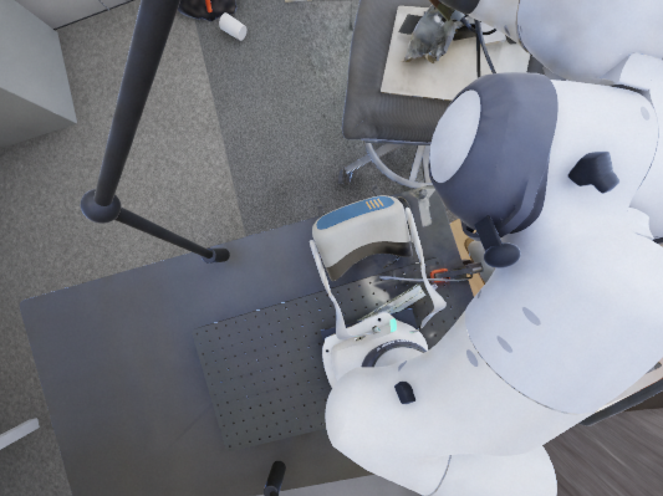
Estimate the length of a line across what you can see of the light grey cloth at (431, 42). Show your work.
True size ≈ 8.5 cm
Edges: (413, 31), (446, 52)
Size in the image = √((446 - 413)² + (52 - 31)²) = 39 px
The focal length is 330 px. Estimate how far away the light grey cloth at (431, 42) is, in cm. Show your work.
Depth = focal length · true size / size in the image = 330 · 8.5 / 39 = 71.9 cm
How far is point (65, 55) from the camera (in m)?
1.744
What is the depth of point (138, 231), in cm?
167.8
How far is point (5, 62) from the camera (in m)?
1.397
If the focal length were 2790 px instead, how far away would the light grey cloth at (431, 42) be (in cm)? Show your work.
Depth = focal length · true size / size in the image = 2790 · 8.5 / 39 = 608.1 cm
